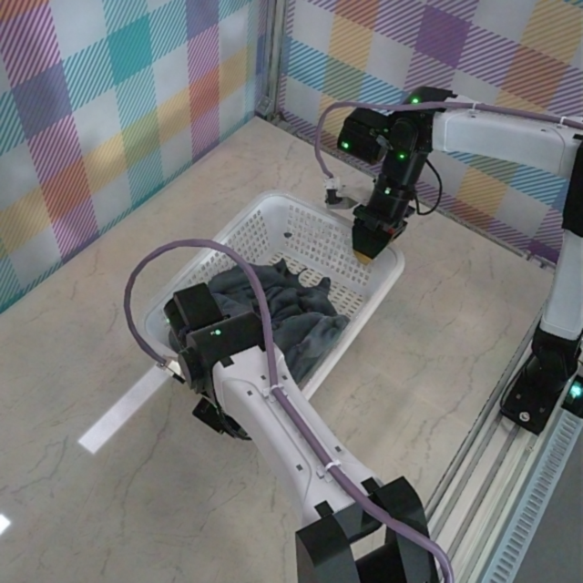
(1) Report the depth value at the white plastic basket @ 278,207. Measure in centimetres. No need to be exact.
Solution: 105 cm
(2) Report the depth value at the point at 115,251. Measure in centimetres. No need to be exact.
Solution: 113 cm
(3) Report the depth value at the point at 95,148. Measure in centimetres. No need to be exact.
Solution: 105 cm
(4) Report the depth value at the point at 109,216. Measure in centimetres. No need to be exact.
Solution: 118 cm
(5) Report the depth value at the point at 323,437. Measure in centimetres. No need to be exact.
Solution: 50 cm
